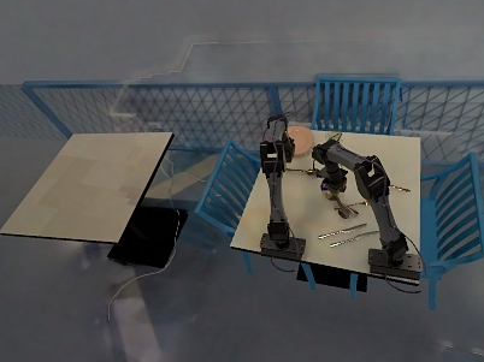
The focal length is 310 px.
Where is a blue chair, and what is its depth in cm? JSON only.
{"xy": [371, 131], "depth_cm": 211.4}
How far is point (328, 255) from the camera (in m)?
1.328
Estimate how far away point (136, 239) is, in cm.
246.2
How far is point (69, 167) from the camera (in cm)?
200.4
